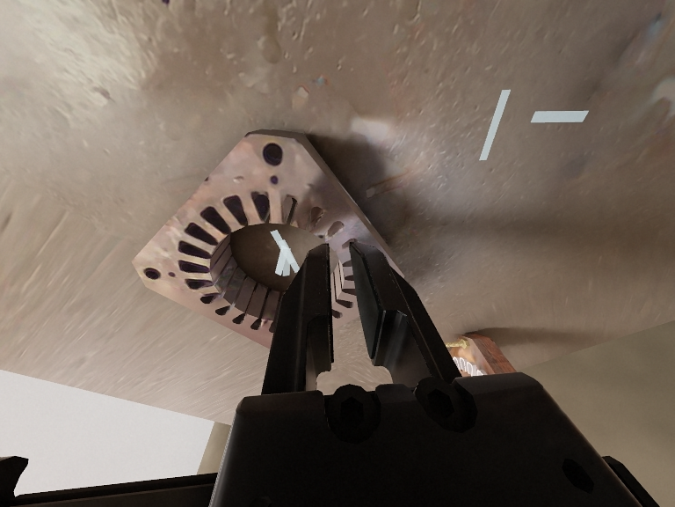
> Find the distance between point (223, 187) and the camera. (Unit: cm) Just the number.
9.2
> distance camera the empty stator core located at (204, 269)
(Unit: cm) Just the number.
12.2
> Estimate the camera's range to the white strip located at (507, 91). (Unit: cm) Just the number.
10.3
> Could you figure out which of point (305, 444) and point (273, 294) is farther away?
point (273, 294)
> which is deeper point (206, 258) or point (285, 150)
point (206, 258)
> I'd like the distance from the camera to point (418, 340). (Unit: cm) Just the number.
4.4
